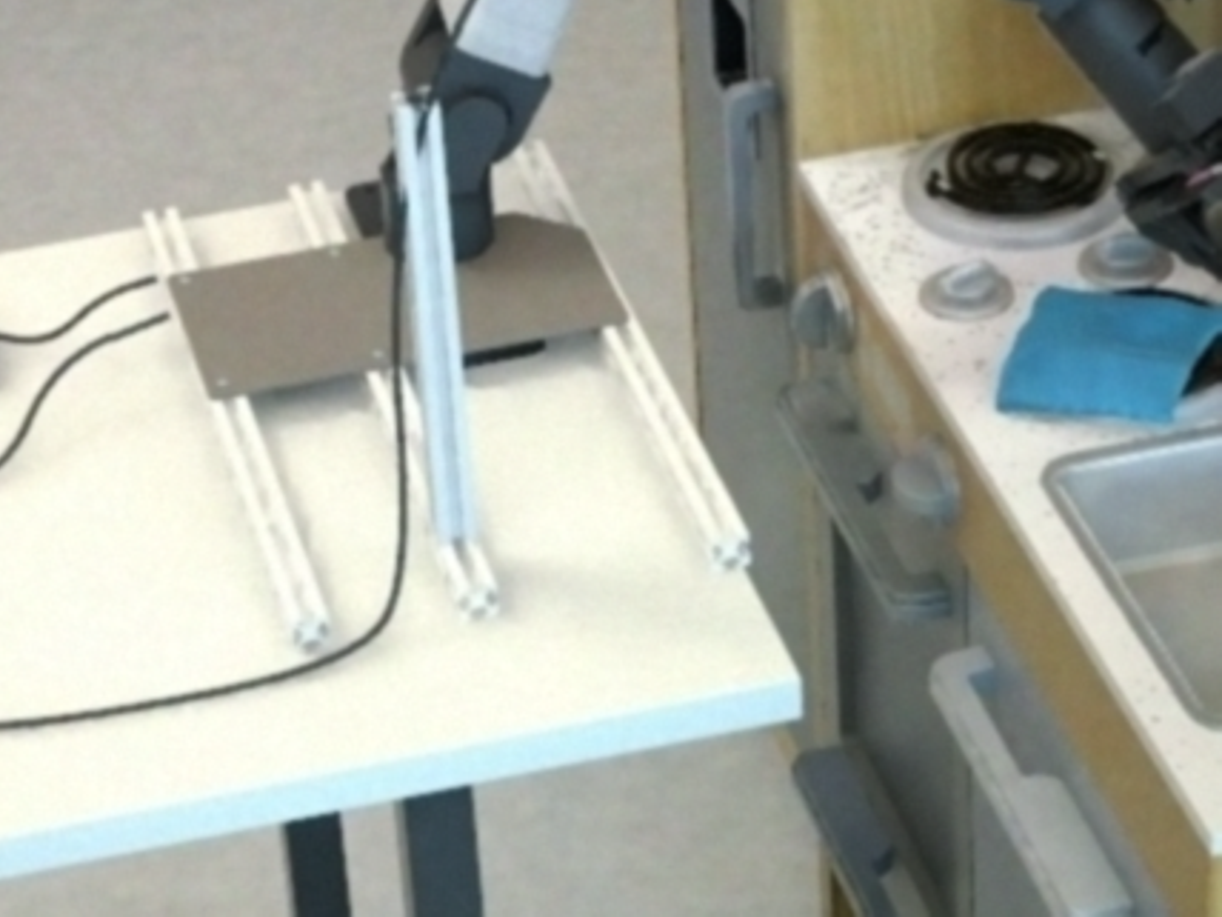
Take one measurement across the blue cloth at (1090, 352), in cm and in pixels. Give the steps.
Physical size ≈ 10.4 cm
Opposite edges: (1010, 348), (1199, 359)
Apparent size = √((1199 - 1010)² + (359 - 348)²) = 189 px
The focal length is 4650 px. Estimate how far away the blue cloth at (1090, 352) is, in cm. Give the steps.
Depth = focal length · physical size / apparent size = 4650 · 10.4 / 189 = 255.9 cm
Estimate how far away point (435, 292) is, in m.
2.257
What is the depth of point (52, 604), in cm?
235.4
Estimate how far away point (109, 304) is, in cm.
259.5
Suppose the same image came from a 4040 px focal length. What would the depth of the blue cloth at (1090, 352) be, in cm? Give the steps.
Depth = focal length · physical size / apparent size = 4040 · 10.4 / 189 = 222.3 cm
